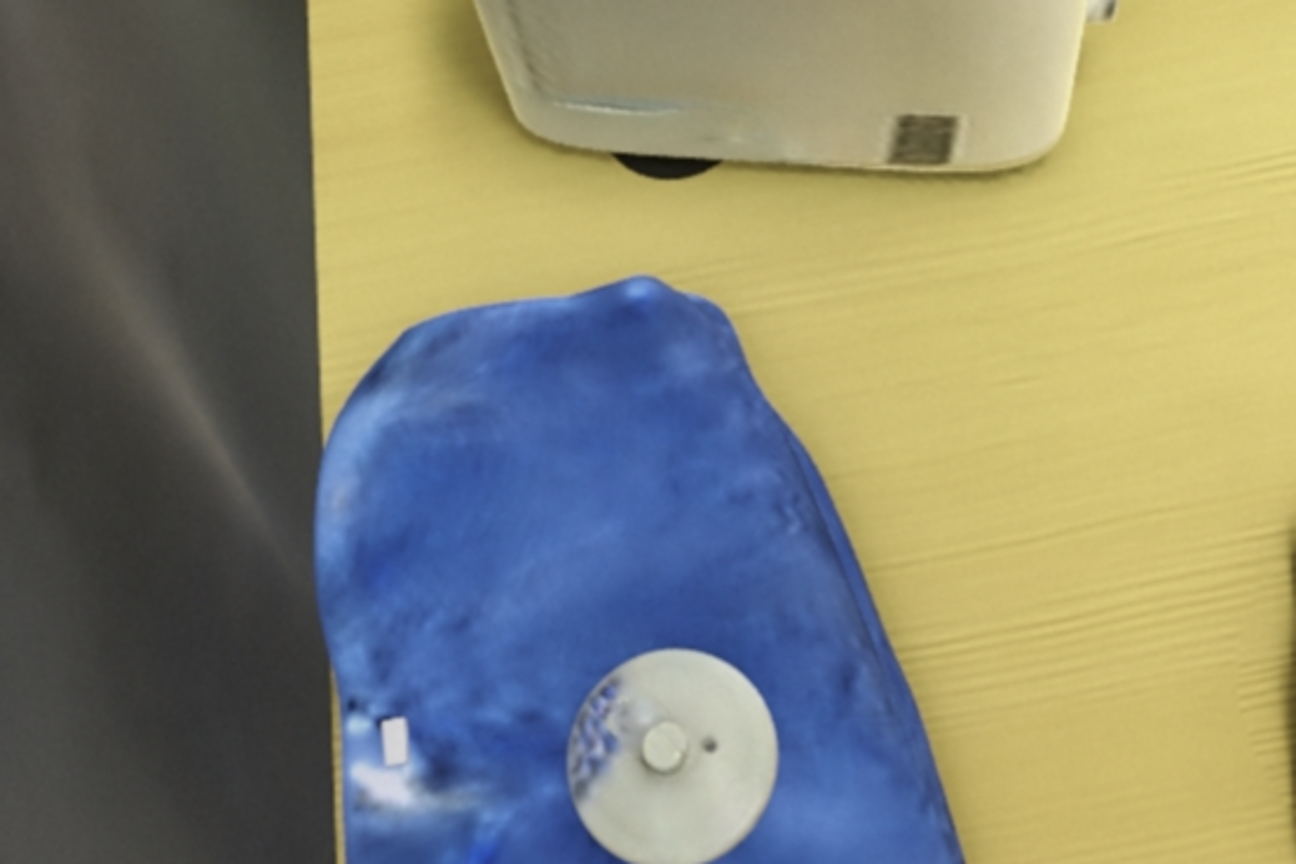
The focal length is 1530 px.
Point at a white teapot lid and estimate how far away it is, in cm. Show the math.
Location: (671, 794)
Edge pixels: (595, 836), (749, 682)
Size in pixels = √((749 - 595)² + (836 - 682)²) = 218 px
True size ≈ 6.2 cm
Depth = focal length × true size / size in pixels = 1530 × 6.2 / 218 = 43.5 cm
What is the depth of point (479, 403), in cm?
51.5
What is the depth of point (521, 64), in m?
0.57
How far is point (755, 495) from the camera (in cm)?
50.1
